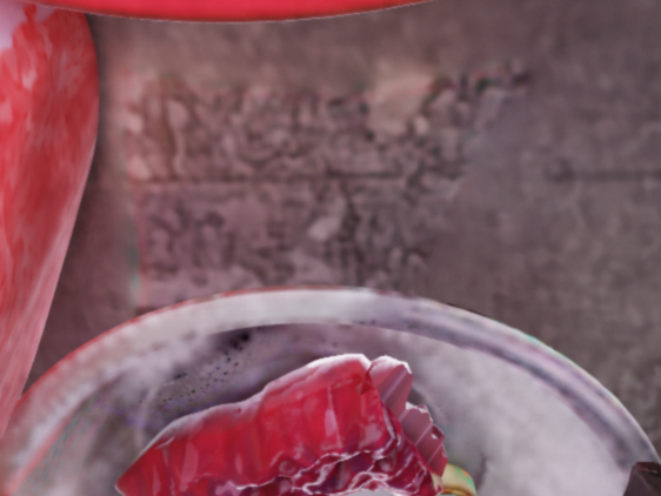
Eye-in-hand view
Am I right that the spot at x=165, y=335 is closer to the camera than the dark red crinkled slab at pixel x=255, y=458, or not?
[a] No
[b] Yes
[b] Yes
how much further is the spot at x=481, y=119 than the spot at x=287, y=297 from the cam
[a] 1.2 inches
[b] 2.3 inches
[b] 2.3 inches
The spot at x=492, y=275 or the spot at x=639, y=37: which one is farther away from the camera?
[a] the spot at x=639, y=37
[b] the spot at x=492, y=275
[b] the spot at x=492, y=275
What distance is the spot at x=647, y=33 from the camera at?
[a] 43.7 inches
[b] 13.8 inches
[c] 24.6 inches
[b] 13.8 inches
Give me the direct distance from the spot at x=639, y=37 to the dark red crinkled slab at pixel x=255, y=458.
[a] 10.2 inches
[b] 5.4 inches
[a] 10.2 inches
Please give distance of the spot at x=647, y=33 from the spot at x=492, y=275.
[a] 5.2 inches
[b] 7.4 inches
[a] 5.2 inches
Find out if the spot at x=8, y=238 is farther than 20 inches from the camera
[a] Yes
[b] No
[b] No
